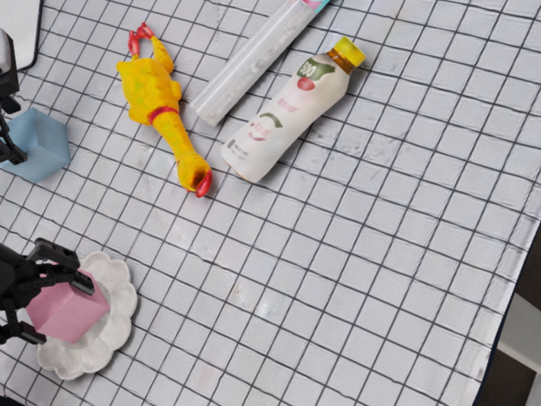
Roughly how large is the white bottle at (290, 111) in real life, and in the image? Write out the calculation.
Physical span ~ 20.1 cm
Opposite edges: (234, 169), (345, 56)
Span in pixels = sqrt((345 - 234)**2 + (169 - 56)**2) = 158 px
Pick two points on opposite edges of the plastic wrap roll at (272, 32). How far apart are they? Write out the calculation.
Physical span ~ 4.6 cm
Opposite edges: (261, 23), (287, 46)
Span in pixels = sqrt((287 - 261)**2 + (46 - 23)**2) = 35 px
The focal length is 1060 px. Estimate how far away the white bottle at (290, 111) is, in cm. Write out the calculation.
Distance from the camera = focal length * physical span / span in pixels = 1060 * 20.1 / 158 = 134.8 cm
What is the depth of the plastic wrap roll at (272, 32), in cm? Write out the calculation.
Distance from the camera = focal length * physical span / span in pixels = 1060 * 4.6 / 35 = 139.3 cm
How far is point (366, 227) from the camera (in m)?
1.291
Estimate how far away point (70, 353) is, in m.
1.413
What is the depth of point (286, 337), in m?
1.283
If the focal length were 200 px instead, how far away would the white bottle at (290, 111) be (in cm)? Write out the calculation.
Distance from the camera = focal length * physical span / span in pixels = 200 * 20.1 / 158 = 25.4 cm
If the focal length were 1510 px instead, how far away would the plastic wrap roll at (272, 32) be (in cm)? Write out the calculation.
Distance from the camera = focal length * physical span / span in pixels = 1510 * 4.6 / 35 = 198.5 cm
